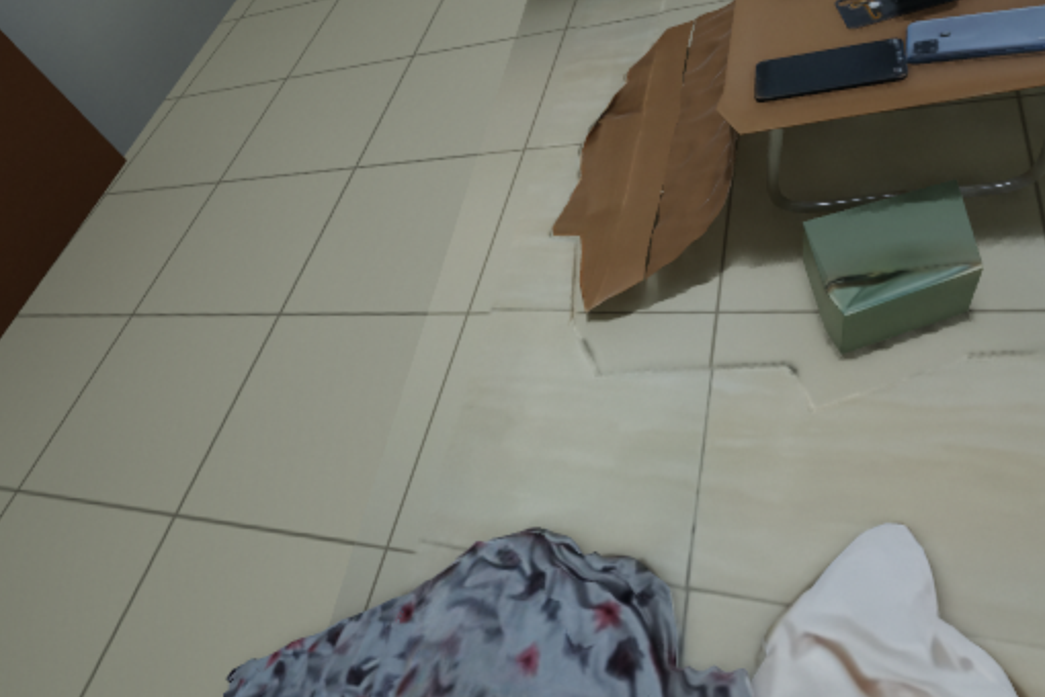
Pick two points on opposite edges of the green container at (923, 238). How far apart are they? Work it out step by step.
Physical size ≈ 17.2 cm
Opposite edges: (873, 203), (915, 329)
Size in pixels = sqrt((915 - 873)^2 + (329 - 203)^2) = 133 px
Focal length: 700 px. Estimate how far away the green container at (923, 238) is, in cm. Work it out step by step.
Distance = focal length * physical size / size in pixels = 700 * 17.2 / 133 = 90.5 cm
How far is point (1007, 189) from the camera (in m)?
0.950
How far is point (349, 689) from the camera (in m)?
0.809
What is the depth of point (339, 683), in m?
0.818
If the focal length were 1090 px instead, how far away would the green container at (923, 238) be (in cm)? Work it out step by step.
Distance = focal length * physical size / size in pixels = 1090 * 17.2 / 133 = 141.0 cm
